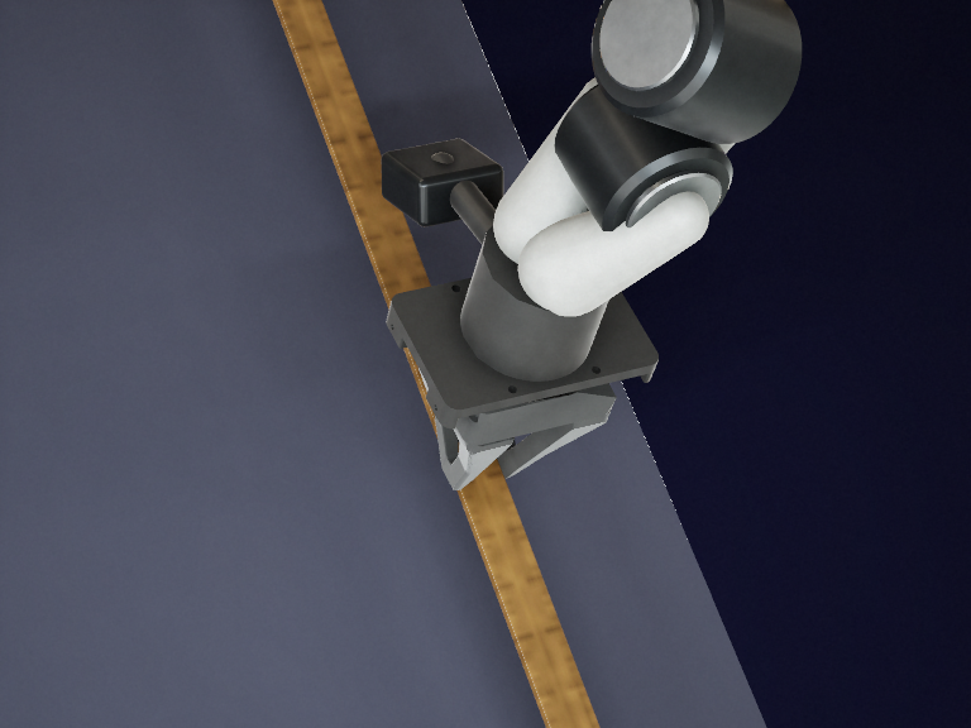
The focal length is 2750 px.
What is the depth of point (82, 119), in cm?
131.0
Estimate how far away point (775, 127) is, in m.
1.454
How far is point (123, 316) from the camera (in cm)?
127.3
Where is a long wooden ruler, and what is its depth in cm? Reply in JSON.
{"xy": [314, 51], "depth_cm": 130.5}
